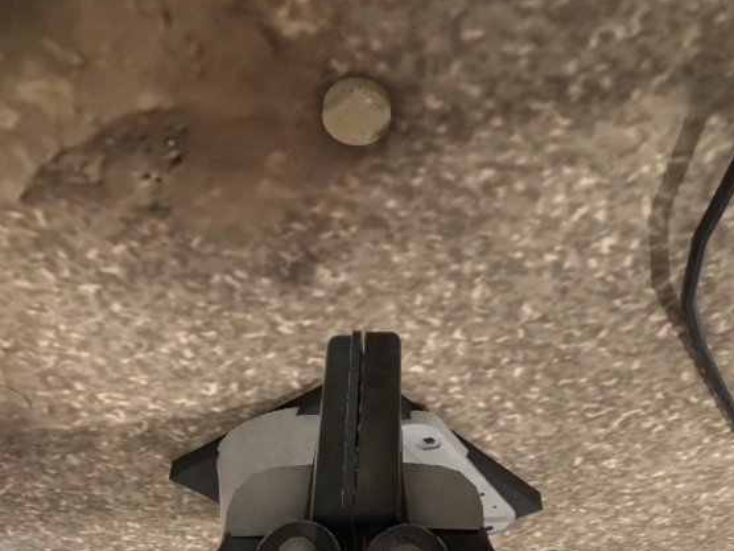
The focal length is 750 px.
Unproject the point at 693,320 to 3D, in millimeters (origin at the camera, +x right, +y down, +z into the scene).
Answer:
(171, 23, 383)

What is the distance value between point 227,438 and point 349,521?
384 mm

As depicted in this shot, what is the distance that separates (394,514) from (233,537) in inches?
0.93

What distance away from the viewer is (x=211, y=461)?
0.49 m

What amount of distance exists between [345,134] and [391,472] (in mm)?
219

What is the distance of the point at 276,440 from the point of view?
448mm

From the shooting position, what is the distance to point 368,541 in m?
0.11

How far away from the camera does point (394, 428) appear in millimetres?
116

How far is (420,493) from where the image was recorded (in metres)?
0.11

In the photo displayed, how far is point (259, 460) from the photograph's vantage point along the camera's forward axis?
1.467 ft

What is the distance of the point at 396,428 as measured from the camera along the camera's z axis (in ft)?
0.38

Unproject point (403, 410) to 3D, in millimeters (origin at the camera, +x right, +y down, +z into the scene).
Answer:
(22, 81, 451)

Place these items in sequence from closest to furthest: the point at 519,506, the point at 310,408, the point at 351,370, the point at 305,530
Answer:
the point at 305,530, the point at 351,370, the point at 310,408, the point at 519,506

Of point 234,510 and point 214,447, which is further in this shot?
point 214,447

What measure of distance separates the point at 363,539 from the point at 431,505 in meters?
0.01

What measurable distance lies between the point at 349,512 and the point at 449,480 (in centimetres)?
1.7

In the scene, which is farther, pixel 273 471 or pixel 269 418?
pixel 269 418

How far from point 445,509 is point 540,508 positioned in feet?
1.51

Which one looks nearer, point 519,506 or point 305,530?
point 305,530

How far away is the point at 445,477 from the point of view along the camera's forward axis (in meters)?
0.11

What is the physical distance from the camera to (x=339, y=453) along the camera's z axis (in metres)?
0.11

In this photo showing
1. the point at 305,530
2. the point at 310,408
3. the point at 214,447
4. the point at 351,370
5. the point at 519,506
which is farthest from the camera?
the point at 519,506

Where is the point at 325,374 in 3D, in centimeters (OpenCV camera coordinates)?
(-0.7, 1.7, 12.6)
